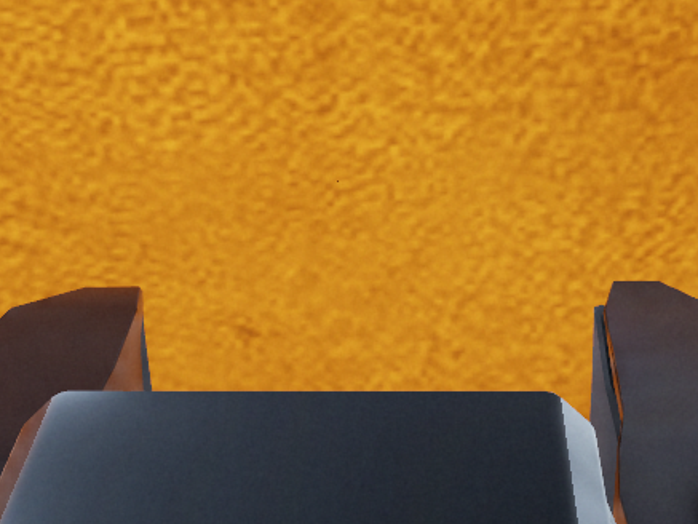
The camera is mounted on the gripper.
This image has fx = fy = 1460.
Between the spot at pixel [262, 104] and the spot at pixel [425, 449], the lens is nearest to the spot at pixel [425, 449].
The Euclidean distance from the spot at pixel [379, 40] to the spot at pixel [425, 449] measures thirteen centimetres.
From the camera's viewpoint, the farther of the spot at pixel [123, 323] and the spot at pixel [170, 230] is the spot at pixel [170, 230].
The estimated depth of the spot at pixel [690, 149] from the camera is twenty centimetres.
